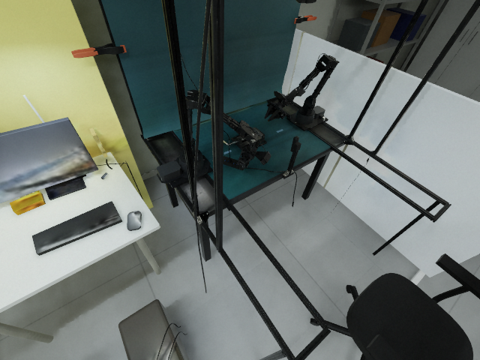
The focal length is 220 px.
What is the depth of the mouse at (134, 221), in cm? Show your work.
Physical size: about 9.0 cm
Opposite edges: (134, 211), (134, 230)
Size in the image = 230 - 211 = 19 px
Distance from the camera = focal length * physical size / size in the image = 220 * 9.0 / 19 = 104.2 cm
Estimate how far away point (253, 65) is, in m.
1.61
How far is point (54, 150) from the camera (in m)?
1.04
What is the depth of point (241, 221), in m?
1.08
